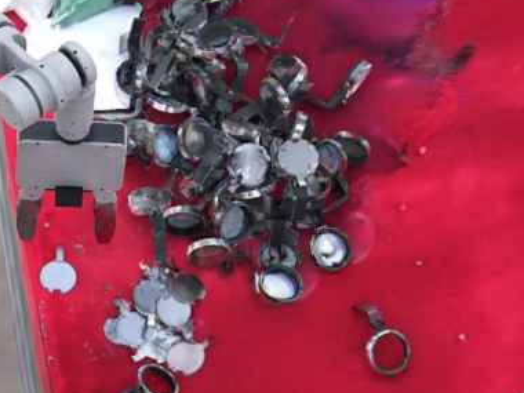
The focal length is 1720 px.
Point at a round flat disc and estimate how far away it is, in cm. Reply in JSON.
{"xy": [58, 270], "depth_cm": 268.1}
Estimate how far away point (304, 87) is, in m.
2.787
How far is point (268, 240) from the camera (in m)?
2.705
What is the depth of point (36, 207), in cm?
256.5
